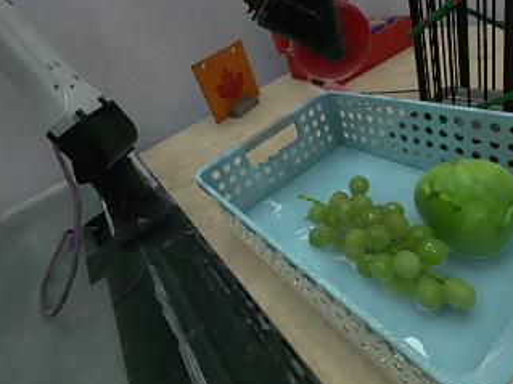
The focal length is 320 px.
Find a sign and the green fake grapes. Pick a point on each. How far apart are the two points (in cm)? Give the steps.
Sign: pixel (229, 81), depth ≈ 68.4 cm
Green fake grapes: pixel (398, 264), depth ≈ 22.5 cm
Difference across the image ≈ 28.4 cm
Depth difference = 68.4 - 22.5 = 45.9 cm
Distance = √(difference across the image² + depth difference²) = √(28.4² + 45.9²) = 54.0 cm
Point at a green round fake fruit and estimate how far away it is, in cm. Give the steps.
Pixel: (475, 228)
Opposite edges: (468, 159), (468, 258)
Span in the image = 258 - 159 = 99 px
Physical span ≈ 7.2 cm
Depth = focal length · physical span / span in the image = 320 · 7.2 / 99 = 23.3 cm
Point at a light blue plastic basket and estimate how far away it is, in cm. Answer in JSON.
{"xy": [480, 357], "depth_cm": 19.6}
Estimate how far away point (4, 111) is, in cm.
62.0
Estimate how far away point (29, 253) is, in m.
0.483
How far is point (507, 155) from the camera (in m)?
0.272
